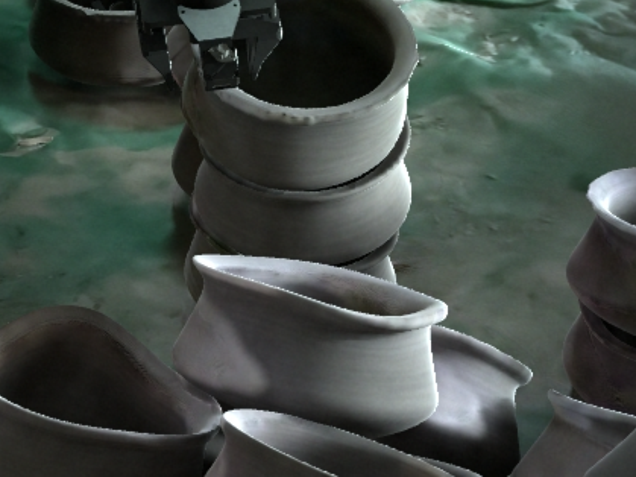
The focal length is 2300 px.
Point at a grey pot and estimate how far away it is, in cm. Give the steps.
Pixel: (374, 388)
Endpoints: (186, 321), (433, 368)
Size in the image = sqrt((433 - 186)^2 + (368 - 321)^2) = 251 px
Real size ≈ 17.1 cm
Distance from the camera = focal length * real size / size in the image = 2300 * 17.1 / 251 = 156.7 cm
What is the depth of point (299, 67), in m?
1.934
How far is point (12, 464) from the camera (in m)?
1.444
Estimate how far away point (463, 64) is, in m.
2.369
